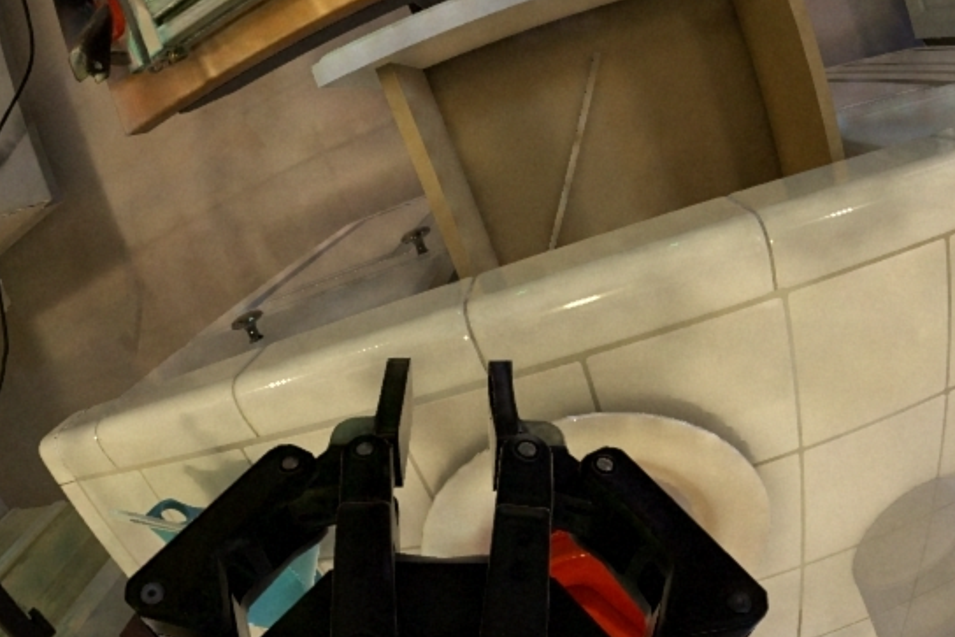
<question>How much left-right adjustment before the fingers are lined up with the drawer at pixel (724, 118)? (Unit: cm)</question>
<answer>right: 21.4 cm</answer>
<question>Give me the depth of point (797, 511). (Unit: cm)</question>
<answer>29.7 cm</answer>
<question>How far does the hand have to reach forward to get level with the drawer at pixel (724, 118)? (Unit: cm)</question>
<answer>27.4 cm</answer>
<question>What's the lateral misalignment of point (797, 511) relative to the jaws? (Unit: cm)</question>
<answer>right: 22.1 cm</answer>
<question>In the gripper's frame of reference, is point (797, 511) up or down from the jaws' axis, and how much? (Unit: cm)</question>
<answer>down: 15.1 cm</answer>
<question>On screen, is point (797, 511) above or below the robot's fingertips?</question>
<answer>below</answer>
